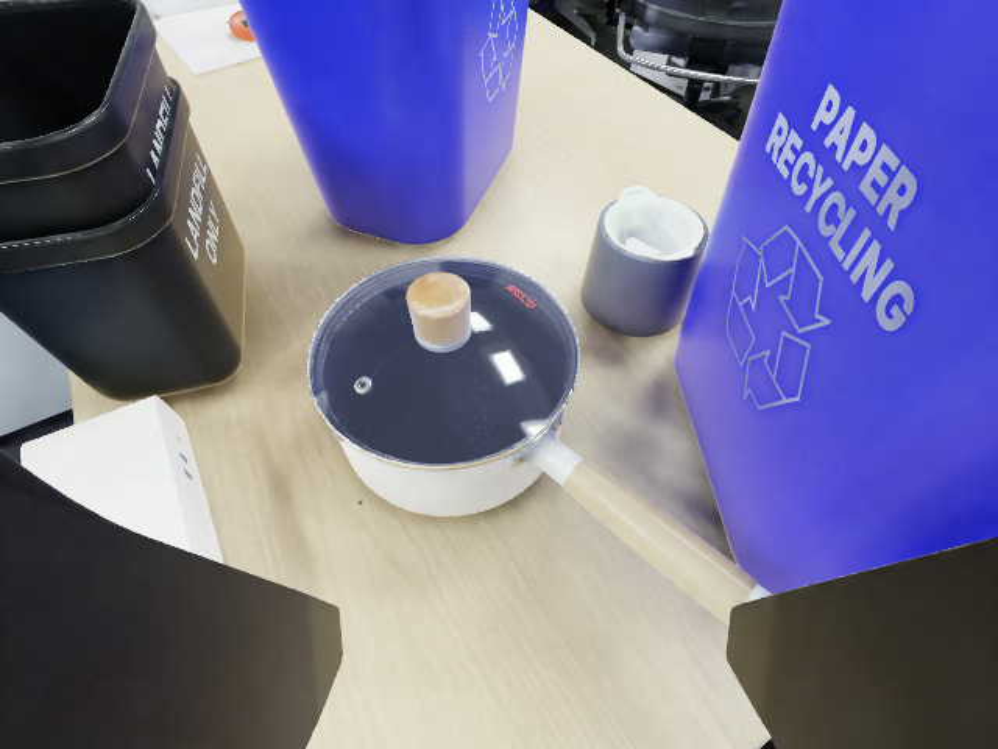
Which is more close to camera, the white saucepan at (x=410, y=492) or the dark grey cup at (x=607, y=295)?
A. the white saucepan
B. the dark grey cup

A

Which is more close to camera, the black bin at (x=166, y=309) or the white cup insert?
A. the white cup insert
B. the black bin

B

What distance is the glass pot lid from the camera at?
A. 14 centimetres
B. 30 centimetres

B

Measured side to side, is the glass pot lid larger than 10 centimetres?
A. No
B. Yes

B

What's the length of the vector from the black bin at (x=166, y=309) to the glass pot lid at (x=491, y=383)?
A. 12 centimetres
B. 21 centimetres

B

